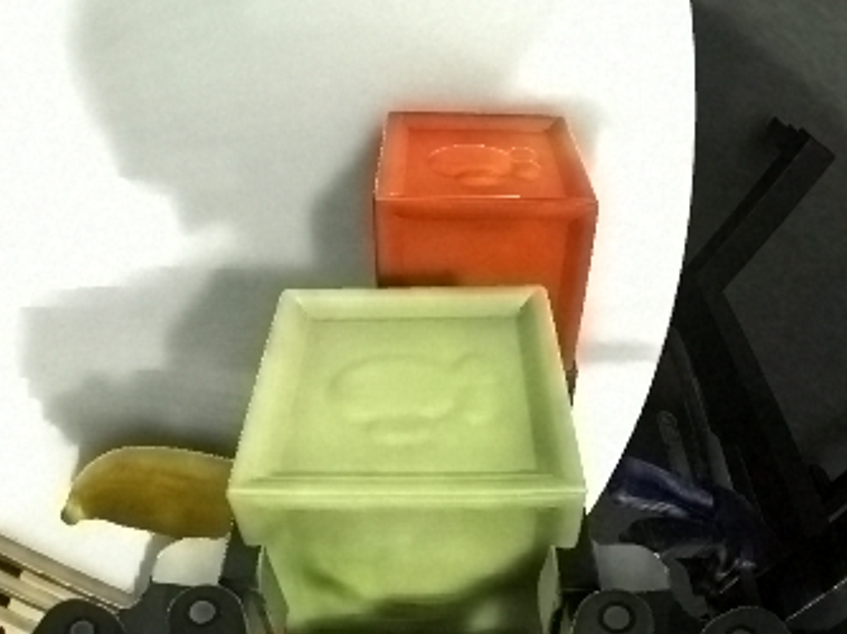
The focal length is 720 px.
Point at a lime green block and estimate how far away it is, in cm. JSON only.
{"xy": [417, 391], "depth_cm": 12.2}
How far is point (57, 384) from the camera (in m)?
0.277
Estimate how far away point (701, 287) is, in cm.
96.8
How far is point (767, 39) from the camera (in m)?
0.933
